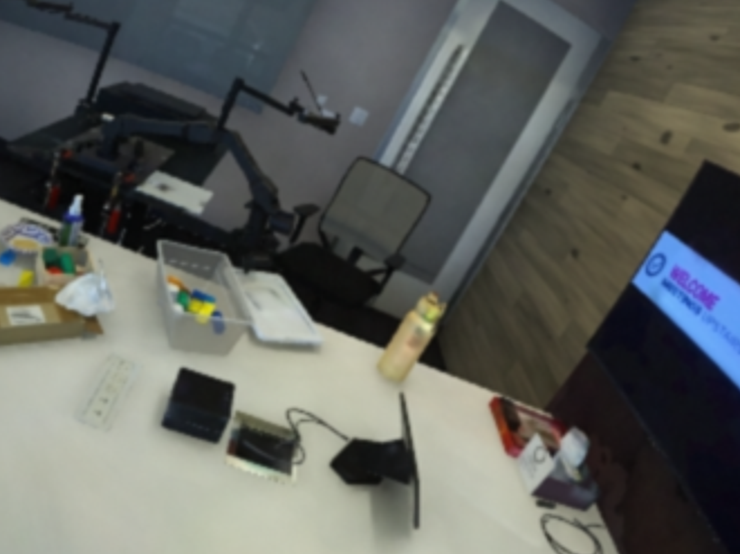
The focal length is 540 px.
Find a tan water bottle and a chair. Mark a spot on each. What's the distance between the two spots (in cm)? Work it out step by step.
Tan water bottle: at (404, 344), depth ≈ 146.0 cm
Chair: at (371, 207), depth ≈ 288.8 cm
Gap across the image ≈ 71.6 cm
Depth gap = 288.8 − 146.0 = 142.8 cm
Distance = √(gap across the image² + depth gap²) = √(71.6² + 142.8²) = 159.7 cm
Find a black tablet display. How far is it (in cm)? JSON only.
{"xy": [368, 460], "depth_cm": 110.8}
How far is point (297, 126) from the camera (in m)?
3.156
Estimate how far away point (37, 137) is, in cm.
136.4
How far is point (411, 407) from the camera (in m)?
1.448
